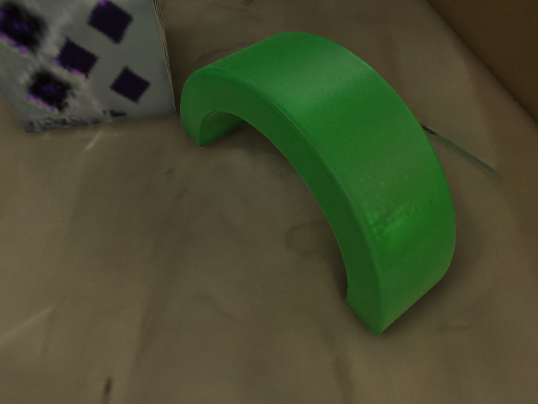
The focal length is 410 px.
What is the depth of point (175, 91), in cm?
23.7
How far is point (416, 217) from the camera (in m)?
0.142
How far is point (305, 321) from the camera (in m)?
0.169
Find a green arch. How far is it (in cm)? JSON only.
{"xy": [357, 168], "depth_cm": 13.2}
